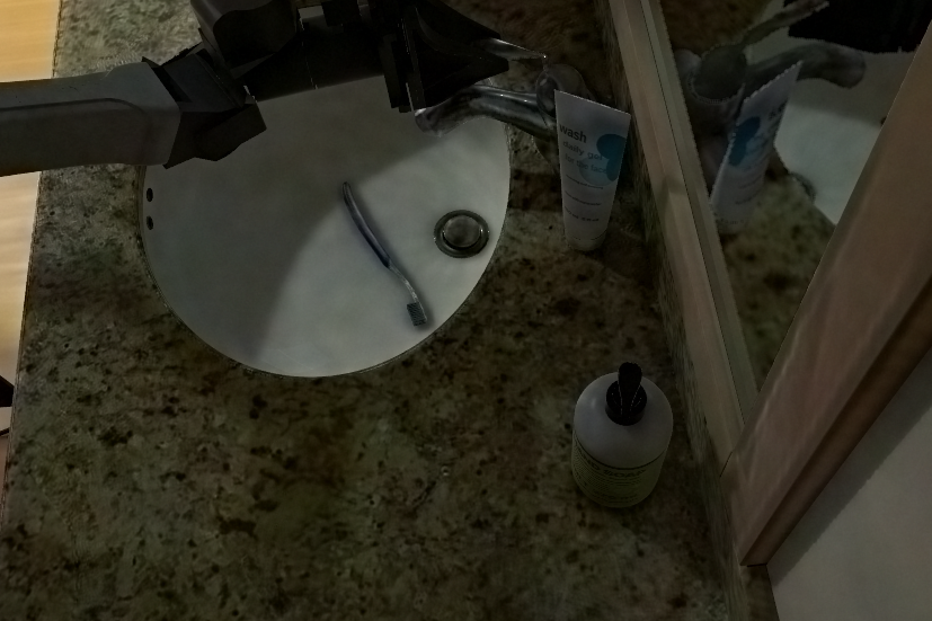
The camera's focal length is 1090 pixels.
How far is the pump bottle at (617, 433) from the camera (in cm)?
74.5
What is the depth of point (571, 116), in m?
0.807
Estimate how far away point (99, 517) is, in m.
0.854
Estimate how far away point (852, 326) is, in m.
0.450
